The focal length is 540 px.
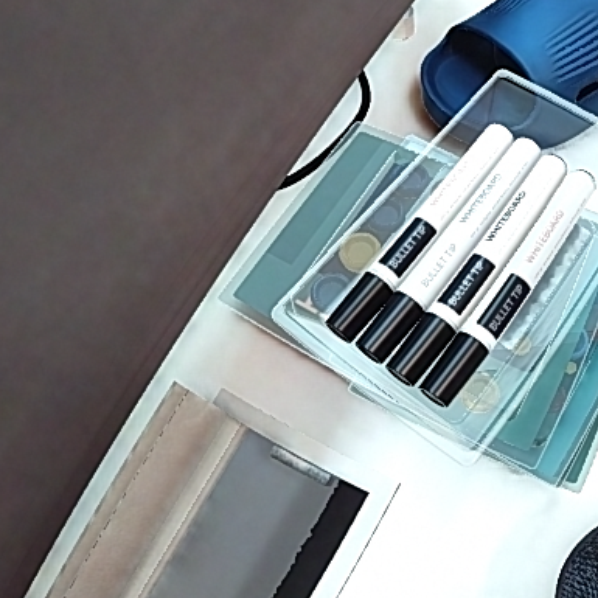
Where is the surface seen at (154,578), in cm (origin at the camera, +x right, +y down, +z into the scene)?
(-8.7, 16.5, 28.4)

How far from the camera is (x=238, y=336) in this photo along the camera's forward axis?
0.32m

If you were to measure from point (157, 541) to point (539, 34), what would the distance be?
0.39m

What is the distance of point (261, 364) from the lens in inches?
12.38

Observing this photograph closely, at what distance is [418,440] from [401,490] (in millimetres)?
28

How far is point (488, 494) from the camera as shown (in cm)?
25.8

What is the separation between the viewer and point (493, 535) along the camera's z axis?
0.820 ft

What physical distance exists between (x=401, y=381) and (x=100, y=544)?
0.18 metres

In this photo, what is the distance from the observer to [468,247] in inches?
9.34

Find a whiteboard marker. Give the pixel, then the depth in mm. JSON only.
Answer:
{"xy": [486, 271], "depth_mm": 228}

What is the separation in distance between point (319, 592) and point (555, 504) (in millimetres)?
129

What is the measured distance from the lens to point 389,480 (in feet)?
0.90

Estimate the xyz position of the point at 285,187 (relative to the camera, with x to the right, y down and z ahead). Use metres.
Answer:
(-0.010, -0.074, 0.355)

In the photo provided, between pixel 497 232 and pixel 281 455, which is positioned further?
pixel 281 455

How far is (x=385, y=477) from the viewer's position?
27.4cm

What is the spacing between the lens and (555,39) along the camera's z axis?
0.956ft
